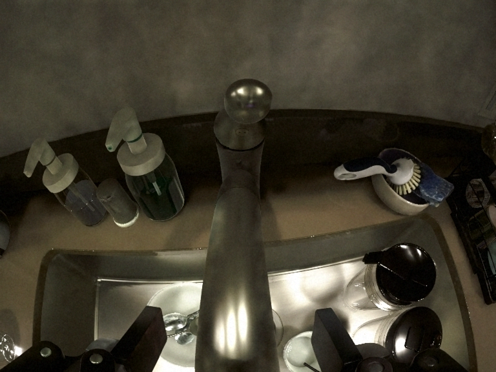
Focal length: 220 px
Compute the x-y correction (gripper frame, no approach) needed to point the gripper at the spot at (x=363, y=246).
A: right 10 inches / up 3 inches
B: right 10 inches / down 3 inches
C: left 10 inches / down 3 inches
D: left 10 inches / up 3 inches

B

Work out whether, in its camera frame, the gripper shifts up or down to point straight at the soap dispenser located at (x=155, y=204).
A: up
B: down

A

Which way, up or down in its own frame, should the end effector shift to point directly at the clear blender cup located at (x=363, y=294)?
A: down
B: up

A

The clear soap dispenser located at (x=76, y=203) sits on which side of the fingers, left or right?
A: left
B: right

A

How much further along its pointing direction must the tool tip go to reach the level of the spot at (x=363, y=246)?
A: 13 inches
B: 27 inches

A

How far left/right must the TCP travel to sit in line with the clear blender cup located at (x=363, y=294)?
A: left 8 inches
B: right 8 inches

B

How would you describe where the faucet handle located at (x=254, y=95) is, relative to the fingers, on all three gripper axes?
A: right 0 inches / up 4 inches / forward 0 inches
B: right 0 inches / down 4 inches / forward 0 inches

A

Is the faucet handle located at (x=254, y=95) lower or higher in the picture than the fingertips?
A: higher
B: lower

A

